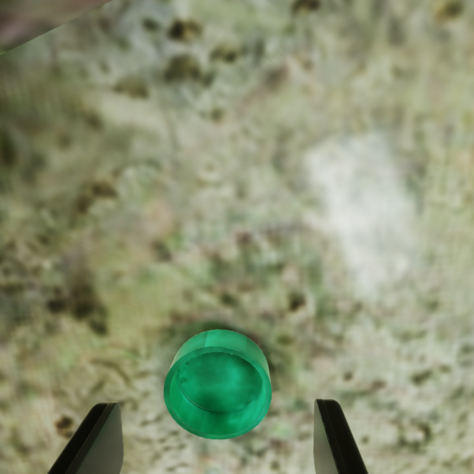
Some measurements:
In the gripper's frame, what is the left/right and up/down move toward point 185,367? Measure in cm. 1.3 left / 0.7 up
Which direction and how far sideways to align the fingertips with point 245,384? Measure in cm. 0.7 right
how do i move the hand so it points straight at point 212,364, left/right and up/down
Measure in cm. 0.3 left / 0.8 up
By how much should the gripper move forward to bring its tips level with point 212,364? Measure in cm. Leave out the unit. 1.3
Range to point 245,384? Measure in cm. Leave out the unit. 9.2
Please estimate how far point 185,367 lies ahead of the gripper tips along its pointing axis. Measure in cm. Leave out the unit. 1.3
